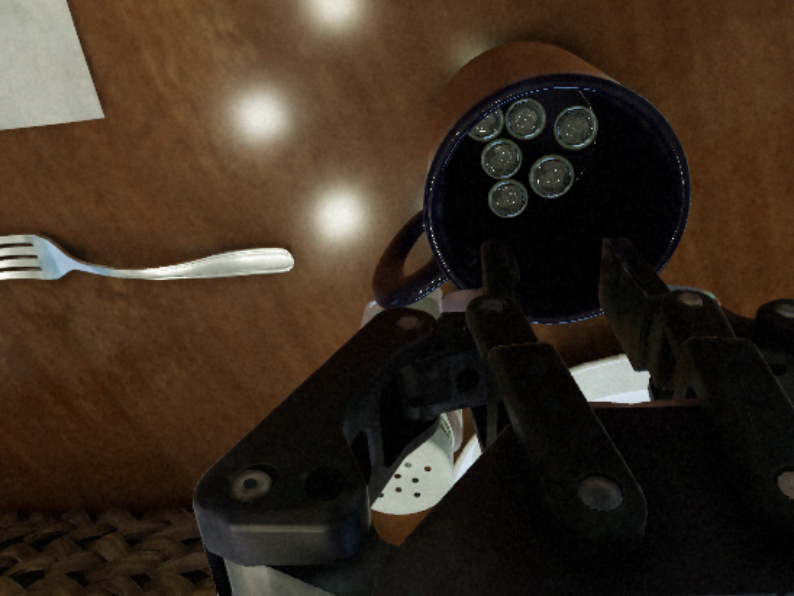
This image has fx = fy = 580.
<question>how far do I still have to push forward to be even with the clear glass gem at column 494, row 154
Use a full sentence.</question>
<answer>The axial distance from the jaws to the clear glass gem at column 494, row 154 is 93mm.</answer>
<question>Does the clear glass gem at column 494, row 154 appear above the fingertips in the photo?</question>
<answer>Yes.</answer>
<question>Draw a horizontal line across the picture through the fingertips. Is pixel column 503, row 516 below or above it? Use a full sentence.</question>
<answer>In the picture, pixel column 503, row 516 is below the fingertips.</answer>
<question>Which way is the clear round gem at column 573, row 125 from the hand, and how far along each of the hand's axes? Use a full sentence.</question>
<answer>Along the gripper's own axes, the clear round gem at column 573, row 125 is offset from the fingertips by 23mm to the right, 24mm up and 91mm forward.</answer>
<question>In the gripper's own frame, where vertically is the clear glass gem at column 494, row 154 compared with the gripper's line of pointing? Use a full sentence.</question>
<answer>Viewed through the wrist-mounted camera, the clear glass gem at column 494, row 154 is displaced vertically from the gripper's boresight by 11mm up.</answer>
